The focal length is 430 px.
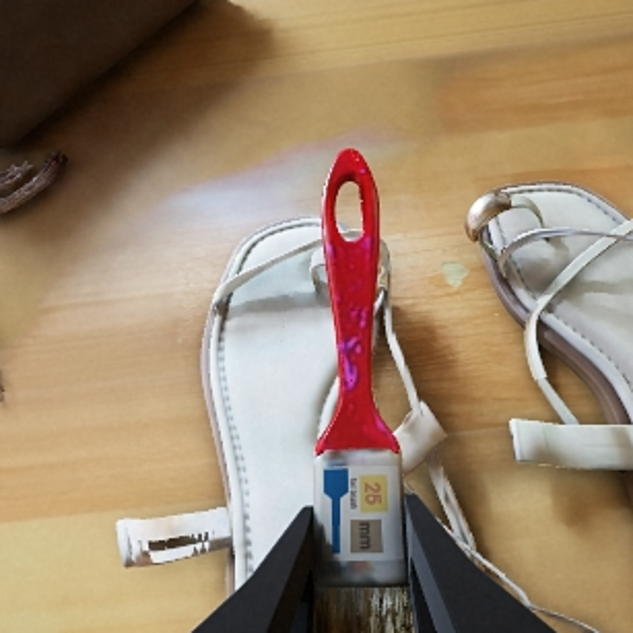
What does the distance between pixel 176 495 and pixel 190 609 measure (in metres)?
0.051

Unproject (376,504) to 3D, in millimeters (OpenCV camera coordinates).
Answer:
(15, 46, 97)

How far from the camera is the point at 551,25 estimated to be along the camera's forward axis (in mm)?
358

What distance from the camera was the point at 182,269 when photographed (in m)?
0.279

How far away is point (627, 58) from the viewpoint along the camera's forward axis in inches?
12.95

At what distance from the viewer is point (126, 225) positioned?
30.3cm

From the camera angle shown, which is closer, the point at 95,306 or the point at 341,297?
the point at 341,297

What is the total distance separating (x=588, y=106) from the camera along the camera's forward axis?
30.9 cm

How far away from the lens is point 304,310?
24.0cm

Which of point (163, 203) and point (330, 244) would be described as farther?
point (163, 203)

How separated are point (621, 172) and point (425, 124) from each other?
0.132 m

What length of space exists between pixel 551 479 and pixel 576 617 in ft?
0.188

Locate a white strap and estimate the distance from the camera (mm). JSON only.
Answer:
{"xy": [568, 415], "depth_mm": 197}

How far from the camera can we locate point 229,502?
0.193 m

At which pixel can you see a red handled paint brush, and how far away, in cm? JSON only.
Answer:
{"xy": [372, 481], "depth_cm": 10.0}

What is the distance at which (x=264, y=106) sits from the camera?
0.348m

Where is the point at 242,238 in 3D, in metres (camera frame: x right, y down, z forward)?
(-0.045, -0.046, 0.286)

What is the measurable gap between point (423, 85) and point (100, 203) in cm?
24.7

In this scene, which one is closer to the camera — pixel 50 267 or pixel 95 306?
pixel 95 306
